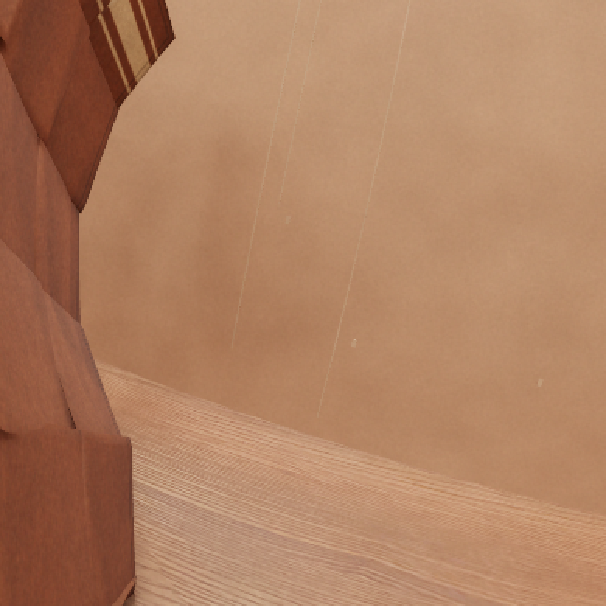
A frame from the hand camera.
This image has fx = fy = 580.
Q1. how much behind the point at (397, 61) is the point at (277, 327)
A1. 76 millimeters

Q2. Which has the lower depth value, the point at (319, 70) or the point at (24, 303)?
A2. the point at (24, 303)

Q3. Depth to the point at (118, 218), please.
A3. 537 millimeters

